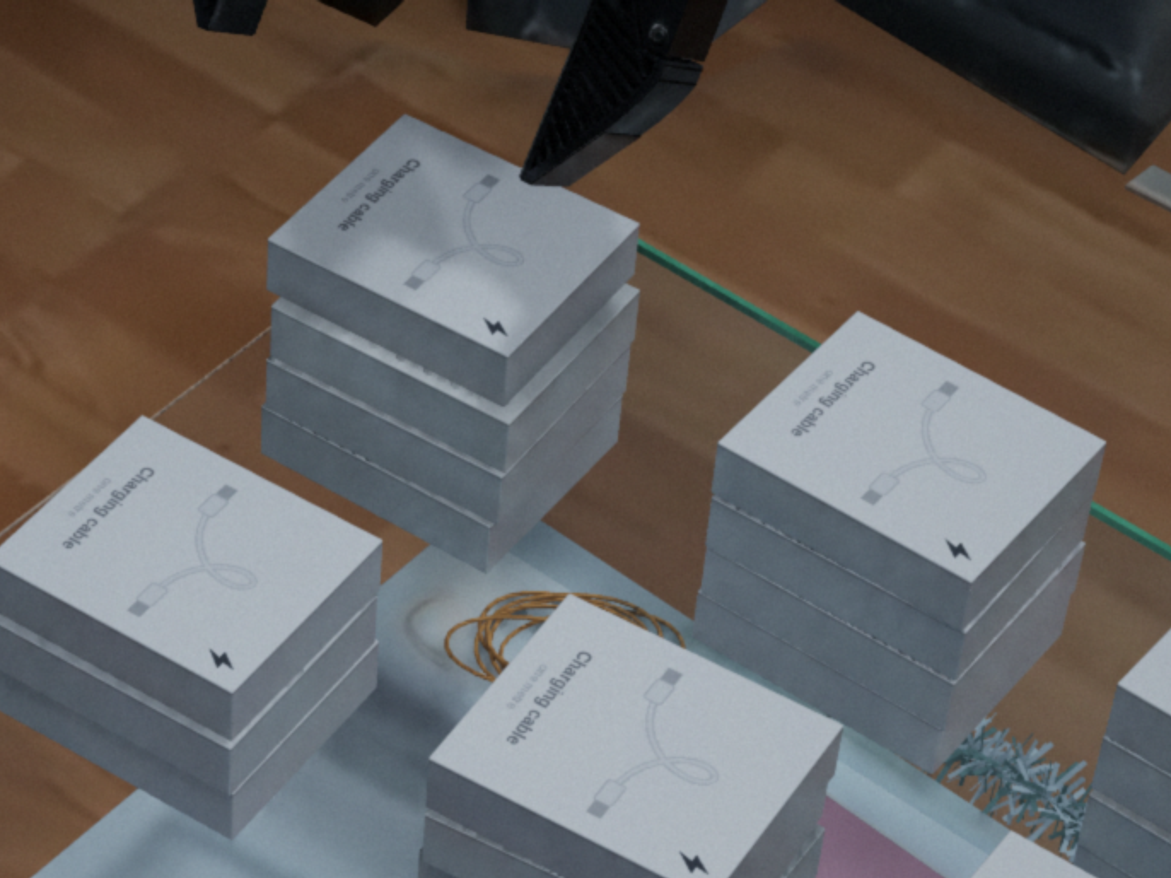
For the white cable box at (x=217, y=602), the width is 8.3cm.
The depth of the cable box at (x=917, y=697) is 107.7cm.
